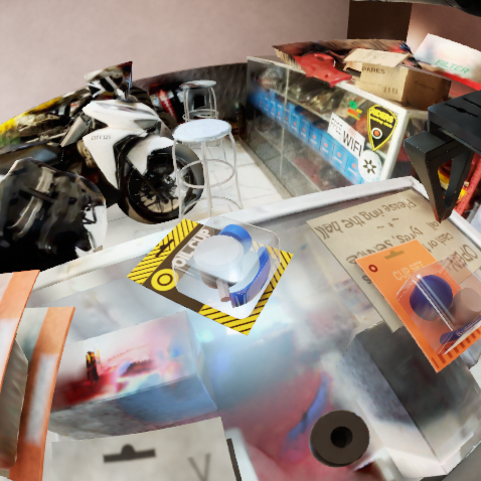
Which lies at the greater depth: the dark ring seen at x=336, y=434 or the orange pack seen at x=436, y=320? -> The orange pack.
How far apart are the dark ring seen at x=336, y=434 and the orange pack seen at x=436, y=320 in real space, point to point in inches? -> 4.1 inches.
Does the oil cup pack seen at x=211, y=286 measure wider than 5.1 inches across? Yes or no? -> No.
